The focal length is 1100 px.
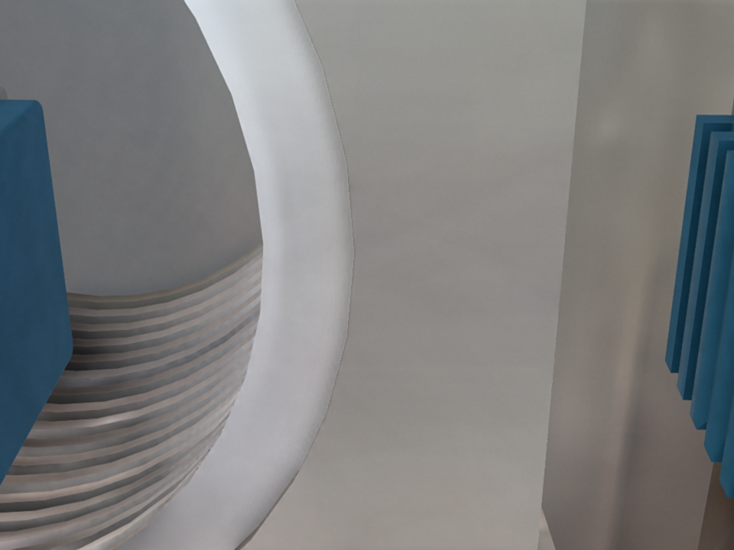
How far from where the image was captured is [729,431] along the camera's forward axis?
0.070 meters

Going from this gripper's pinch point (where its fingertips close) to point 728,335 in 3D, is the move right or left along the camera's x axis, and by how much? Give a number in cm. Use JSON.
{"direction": "right", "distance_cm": 2.3}

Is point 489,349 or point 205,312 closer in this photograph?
point 489,349

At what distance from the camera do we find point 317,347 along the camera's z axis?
9.0 centimetres

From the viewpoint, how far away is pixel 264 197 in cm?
8.4

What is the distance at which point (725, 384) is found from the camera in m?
0.071

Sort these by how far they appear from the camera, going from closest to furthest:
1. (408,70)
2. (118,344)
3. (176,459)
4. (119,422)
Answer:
(408,70) < (176,459) < (119,422) < (118,344)

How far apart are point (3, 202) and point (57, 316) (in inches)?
0.57

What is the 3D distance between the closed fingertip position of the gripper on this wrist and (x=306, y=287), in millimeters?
7

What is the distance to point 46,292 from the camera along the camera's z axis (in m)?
0.082

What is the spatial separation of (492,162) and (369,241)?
11mm

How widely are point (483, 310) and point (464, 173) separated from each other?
1.1 centimetres

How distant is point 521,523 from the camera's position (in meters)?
0.093

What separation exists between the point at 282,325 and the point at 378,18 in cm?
2.7

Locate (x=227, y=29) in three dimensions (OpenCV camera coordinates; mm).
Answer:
(-10, -18, 79)

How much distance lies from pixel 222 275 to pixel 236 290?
11 mm

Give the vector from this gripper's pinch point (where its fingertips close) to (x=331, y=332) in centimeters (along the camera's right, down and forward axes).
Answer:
(-0.3, 0.8, 0.5)

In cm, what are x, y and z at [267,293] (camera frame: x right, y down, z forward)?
(-0.8, 0.1, 8.8)

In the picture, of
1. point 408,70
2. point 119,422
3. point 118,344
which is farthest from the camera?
point 118,344

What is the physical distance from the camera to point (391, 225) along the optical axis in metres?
0.082

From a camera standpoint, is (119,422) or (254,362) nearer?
(254,362)

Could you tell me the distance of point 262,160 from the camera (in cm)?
8.3

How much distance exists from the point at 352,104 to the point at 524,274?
18 mm

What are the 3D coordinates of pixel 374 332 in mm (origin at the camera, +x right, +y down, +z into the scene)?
(1, 5, 86)

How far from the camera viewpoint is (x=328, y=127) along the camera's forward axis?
0.268ft
